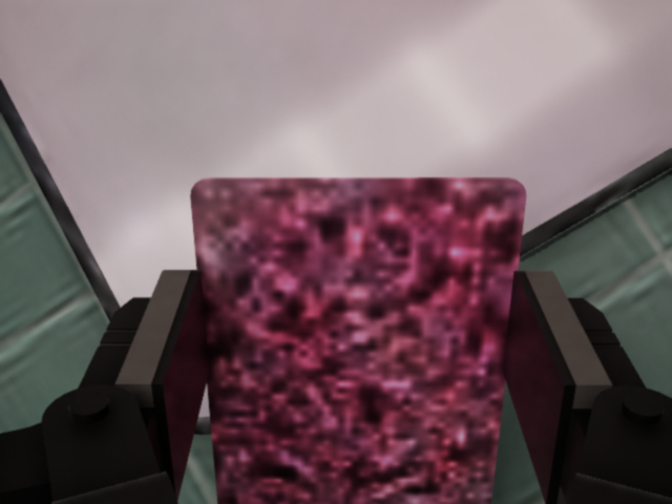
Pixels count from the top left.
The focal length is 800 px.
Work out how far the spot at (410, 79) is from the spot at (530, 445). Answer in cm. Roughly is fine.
13 centimeters.

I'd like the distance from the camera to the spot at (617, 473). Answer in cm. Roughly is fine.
9 centimeters.

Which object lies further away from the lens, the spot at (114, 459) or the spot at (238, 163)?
The spot at (238, 163).

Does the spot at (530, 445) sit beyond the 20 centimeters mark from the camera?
No.

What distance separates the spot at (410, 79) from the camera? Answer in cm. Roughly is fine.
23 centimeters.

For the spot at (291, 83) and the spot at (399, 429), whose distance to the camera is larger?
The spot at (291, 83).

